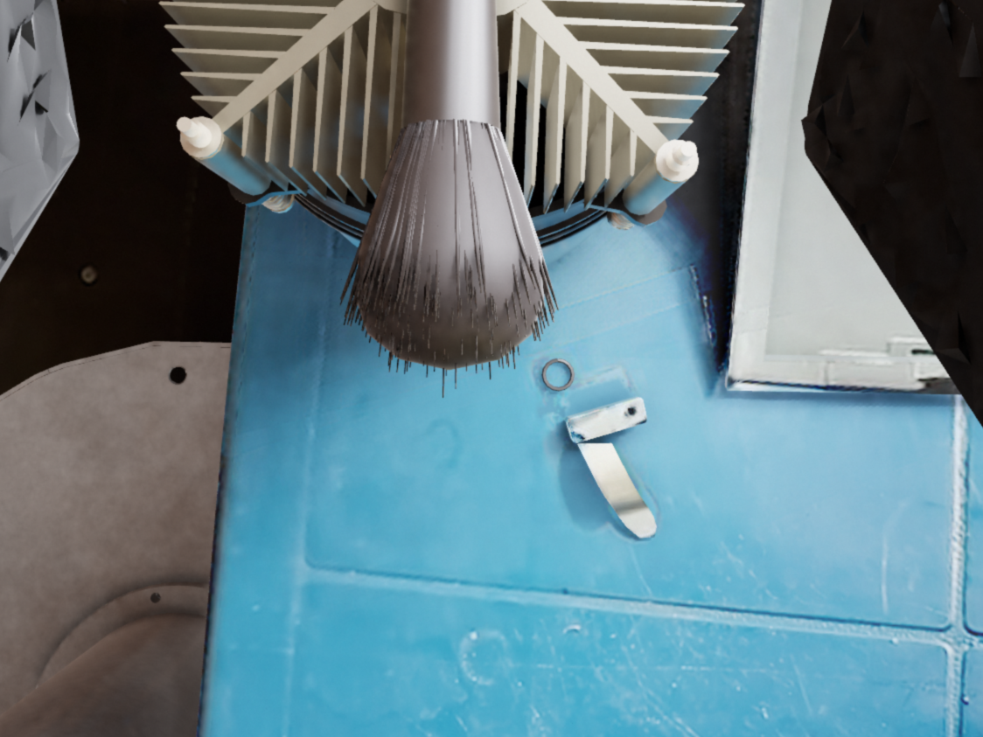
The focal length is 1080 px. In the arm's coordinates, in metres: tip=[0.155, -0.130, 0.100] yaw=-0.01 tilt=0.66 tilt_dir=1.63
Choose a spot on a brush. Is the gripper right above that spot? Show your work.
Brush: at (472, 278)
Where the gripper would land: (460, 153)
Gap right in the picture: about 0.001 m
Gap up in the picture: about -0.018 m
Picture right, in the arm's axes = (cos(yaw), sin(yaw)) = (cos(-0.01), sin(-0.01)) = (1.000, -0.010)
Picture up, in the arm's axes = (-sin(yaw), cos(yaw)) = (0.010, 1.000)
Move = gap right * picture right + gap up * picture up = 0.001 * (1.000, -0.010) + (-0.018) * (0.010, 1.000) = (0.001, -0.018) m
New position = tip + move = (0.155, -0.130) + (0.001, -0.018) = (0.156, -0.148) m
Distance to move = sqrt(0.001^2 + (-0.018)^2) = 0.018 m
Lined up (within 0.02 m)? 0.018 < 0.02, so yes
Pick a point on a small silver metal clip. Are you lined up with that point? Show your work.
Small silver metal clip: at (642, 521)
Where the gripper would land: (460, 153)
Gap right in the picture: about 0.046 m
Gap up in the picture: about -0.073 m
Picture right, in the arm's axes = (cos(yaw), sin(yaw)) = (cos(-0.01), sin(-0.01)) = (1.000, -0.010)
Picture up, in the arm's axes = (-sin(yaw), cos(yaw)) = (0.010, 1.000)
Move = gap right * picture right + gap up * picture up = 0.046 * (1.000, -0.010) + (-0.073) * (0.010, 1.000) = (0.045, -0.073) m
New position = tip + move = (0.155, -0.130) + (0.045, -0.073) = (0.200, -0.203) m
Distance to move = sqrt(0.045^2 + (-0.073)^2) = 0.086 m
Lined up (within 0.02 m)? 0.086 >= 0.02, so no
